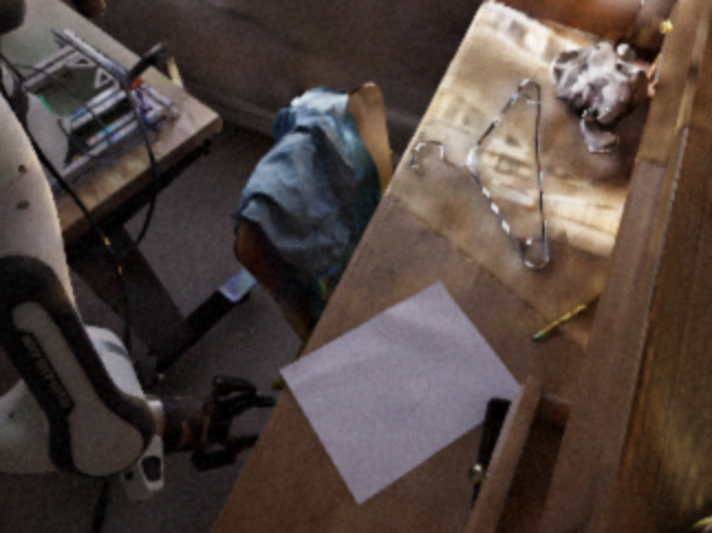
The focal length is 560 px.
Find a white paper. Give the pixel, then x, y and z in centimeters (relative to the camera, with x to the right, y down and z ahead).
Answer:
[393,412], at (5.6, 20.5, 77.5)

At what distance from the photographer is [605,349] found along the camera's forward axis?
0.430m

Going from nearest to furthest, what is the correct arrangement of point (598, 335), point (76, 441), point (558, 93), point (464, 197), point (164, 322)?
1. point (598, 335)
2. point (76, 441)
3. point (464, 197)
4. point (558, 93)
5. point (164, 322)

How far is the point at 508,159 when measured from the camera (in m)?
1.002

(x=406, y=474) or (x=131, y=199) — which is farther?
(x=131, y=199)

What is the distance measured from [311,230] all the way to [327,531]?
0.471m

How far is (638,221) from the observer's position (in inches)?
19.31

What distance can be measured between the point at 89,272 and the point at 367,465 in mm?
683

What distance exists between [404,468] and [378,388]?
0.379ft

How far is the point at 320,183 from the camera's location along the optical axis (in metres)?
0.969

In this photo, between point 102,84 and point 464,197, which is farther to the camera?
point 102,84

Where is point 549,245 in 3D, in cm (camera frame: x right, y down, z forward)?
(32.3, -3.4, 90.9)

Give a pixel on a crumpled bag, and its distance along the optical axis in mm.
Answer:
(616, 86), 967 mm

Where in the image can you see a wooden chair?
(252,256)

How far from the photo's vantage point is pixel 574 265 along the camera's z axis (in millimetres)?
888

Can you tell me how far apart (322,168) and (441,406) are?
44.6 centimetres

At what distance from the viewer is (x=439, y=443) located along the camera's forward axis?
751mm

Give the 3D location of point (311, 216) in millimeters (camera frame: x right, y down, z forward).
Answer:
(-67, -80, 945)

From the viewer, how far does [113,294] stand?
1.207 metres

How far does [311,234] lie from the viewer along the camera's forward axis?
95.5 cm
